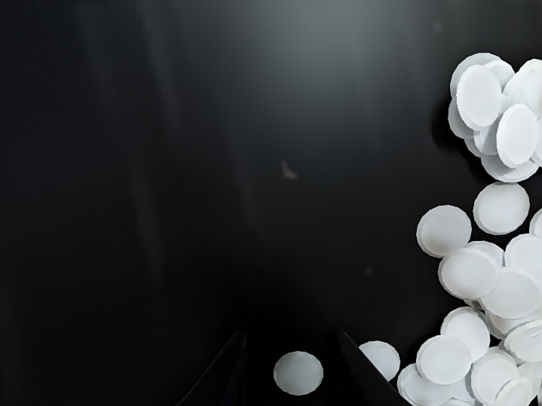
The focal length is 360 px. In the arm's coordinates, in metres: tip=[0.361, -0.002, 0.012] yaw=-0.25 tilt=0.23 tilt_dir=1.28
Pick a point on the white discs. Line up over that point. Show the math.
White discs: at (516, 139)
Spot straight below the gripper: (289, 335)
Error right in the picture ≈ 0.057 m
Error up in the picture ≈ 0.059 m
Picture right, in the arm's axes = (cos(yaw), sin(yaw)) = (cos(-0.25), sin(-0.25)) = (0.969, -0.247)
Picture up, in the arm's axes = (-sin(yaw), cos(yaw)) = (0.247, 0.969)
Move = error right · picture right + error up · picture up = 0.057 · (0.969, -0.247) + 0.059 · (0.247, 0.969) = (0.070, 0.043) m
Target = tip + move = (0.361, -0.002) + (0.070, 0.043) = (0.431, 0.041) m
Length of the move = √(0.070² + 0.043²) = 0.082 m
Lined up before the move (within 0.02 m)? 0.082 ≥ 0.02, so no
